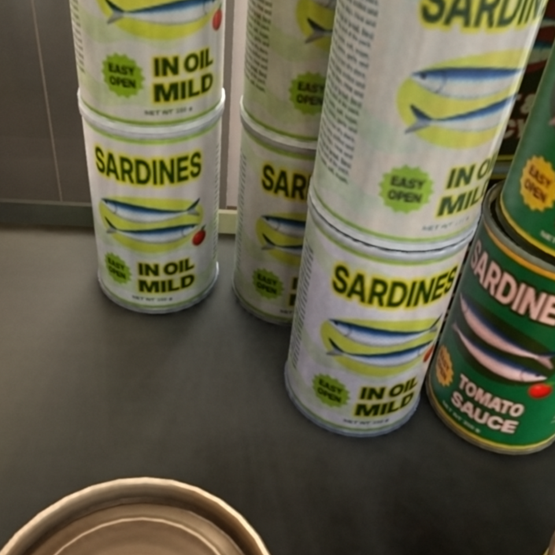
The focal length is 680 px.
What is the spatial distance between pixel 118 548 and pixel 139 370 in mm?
143

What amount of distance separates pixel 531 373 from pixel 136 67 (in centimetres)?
16.2

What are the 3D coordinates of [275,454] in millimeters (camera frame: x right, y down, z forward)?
(-1, 63, 245)

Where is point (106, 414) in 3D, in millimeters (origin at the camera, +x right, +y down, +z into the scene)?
(-63, 50, 252)

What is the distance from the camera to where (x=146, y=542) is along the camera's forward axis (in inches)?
5.10

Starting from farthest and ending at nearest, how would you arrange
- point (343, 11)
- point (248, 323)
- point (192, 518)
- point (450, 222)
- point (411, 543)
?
1. point (248, 323)
2. point (411, 543)
3. point (450, 222)
4. point (343, 11)
5. point (192, 518)

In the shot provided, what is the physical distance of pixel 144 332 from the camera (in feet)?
0.930

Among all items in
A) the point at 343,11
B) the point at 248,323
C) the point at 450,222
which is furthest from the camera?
the point at 248,323

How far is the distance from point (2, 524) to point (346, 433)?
0.389 ft

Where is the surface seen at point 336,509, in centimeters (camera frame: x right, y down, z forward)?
(2.0, 7.7, 23.1)

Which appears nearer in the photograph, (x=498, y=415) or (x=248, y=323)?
(x=498, y=415)

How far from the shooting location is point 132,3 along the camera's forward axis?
20.3 centimetres

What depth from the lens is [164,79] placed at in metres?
0.221

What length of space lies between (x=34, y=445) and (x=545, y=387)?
17.5 cm

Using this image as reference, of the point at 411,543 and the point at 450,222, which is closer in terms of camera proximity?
the point at 450,222

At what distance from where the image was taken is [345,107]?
179mm

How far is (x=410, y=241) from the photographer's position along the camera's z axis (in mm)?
194

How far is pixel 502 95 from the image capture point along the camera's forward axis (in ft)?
0.558

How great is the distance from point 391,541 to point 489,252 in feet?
0.322

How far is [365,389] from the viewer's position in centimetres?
23.6

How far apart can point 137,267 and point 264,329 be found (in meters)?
0.059

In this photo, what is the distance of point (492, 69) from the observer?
0.162 m

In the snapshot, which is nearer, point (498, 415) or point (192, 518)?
point (192, 518)
